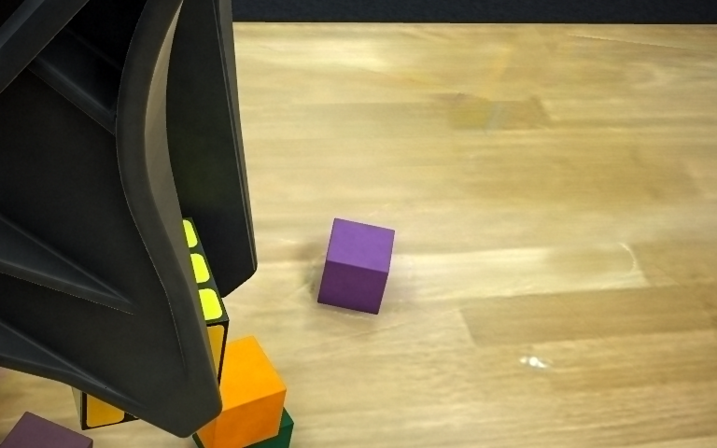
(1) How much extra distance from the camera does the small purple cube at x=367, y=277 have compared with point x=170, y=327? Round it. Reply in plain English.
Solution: With point x=170, y=327 set to zero depth, the small purple cube at x=367, y=277 sits at 11 inches.
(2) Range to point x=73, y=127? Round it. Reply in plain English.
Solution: From where the picture was taken, point x=73, y=127 is about 8 inches away.
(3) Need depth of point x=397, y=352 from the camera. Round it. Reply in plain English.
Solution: The distance between the lens and point x=397, y=352 is 20 inches.
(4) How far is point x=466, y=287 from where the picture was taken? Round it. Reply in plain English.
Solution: Point x=466, y=287 is at a depth of 21 inches.
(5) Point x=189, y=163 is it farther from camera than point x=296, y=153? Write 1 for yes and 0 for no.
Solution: 0
